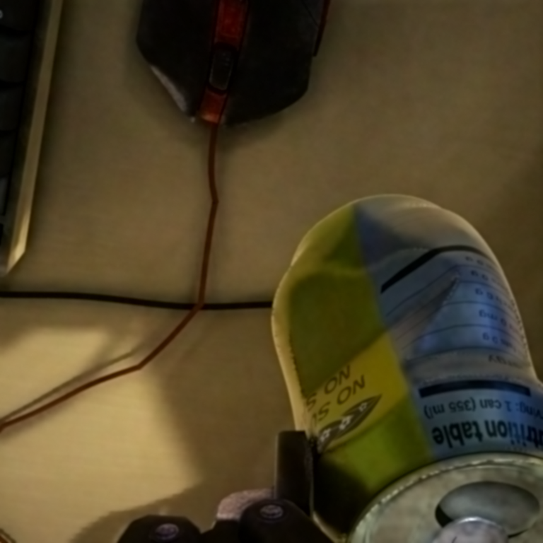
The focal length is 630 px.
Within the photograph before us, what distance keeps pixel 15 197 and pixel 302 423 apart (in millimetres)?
163

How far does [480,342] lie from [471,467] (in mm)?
29

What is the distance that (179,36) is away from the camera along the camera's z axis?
0.221 metres

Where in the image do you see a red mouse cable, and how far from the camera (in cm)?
[212, 148], 26.6 cm

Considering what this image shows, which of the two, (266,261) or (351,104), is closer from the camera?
(351,104)

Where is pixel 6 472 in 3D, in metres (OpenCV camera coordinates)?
(-0.163, 0.124, 0.388)

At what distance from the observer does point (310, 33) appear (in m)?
0.223

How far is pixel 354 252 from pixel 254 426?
8.13 inches

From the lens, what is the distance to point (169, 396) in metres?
0.350

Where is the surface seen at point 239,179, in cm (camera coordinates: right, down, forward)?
(-1.4, -4.1, 28.1)

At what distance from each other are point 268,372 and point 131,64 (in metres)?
0.171

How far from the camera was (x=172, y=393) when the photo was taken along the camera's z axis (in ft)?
1.146

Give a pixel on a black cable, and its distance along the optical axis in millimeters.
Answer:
(61,295), 312 millimeters

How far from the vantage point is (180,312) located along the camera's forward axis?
0.320 meters

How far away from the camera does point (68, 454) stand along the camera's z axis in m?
0.378

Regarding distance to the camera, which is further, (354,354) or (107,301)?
(107,301)

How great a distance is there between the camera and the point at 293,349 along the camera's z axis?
17.7cm

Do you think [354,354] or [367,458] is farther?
[354,354]

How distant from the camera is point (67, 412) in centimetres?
35.9
